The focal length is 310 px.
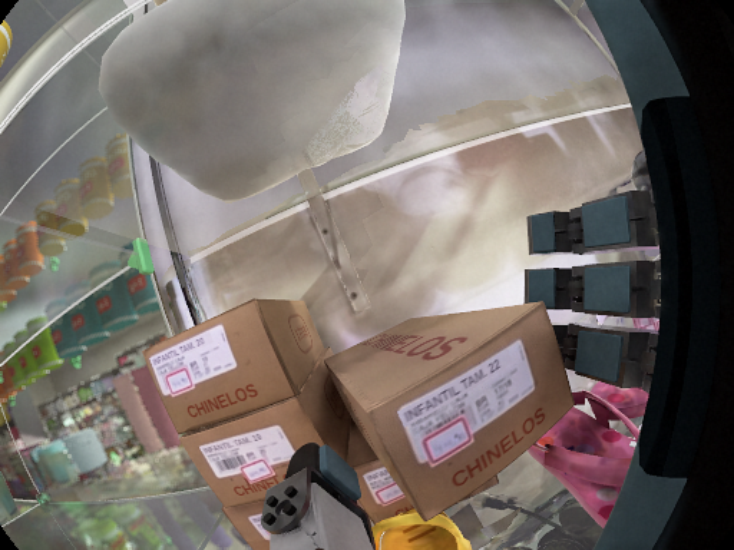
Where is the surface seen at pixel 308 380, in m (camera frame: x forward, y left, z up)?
(0.200, 0.040, -0.073)

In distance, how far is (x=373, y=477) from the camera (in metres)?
0.170

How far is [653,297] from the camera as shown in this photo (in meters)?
0.097

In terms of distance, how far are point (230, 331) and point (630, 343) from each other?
0.691 ft

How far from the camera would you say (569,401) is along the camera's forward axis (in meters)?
0.124

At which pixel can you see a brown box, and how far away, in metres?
(232, 368), 0.164 metres

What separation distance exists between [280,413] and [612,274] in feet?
0.631

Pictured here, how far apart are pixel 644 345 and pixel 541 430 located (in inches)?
2.51

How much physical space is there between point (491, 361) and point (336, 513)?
8.3 cm

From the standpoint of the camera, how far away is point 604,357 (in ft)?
0.368

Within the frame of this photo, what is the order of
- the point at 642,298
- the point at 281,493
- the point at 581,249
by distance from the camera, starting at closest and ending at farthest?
the point at 281,493, the point at 642,298, the point at 581,249

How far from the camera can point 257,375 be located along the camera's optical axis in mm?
164

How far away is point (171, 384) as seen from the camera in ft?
0.530

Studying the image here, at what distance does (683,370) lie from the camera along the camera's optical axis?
0.121 feet

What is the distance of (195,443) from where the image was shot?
0.518 feet

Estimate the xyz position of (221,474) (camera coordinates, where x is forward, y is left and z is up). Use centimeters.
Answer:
(15.7, 9.7, -13.3)

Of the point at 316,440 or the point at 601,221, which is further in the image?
the point at 316,440

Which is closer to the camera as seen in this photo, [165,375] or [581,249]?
[581,249]
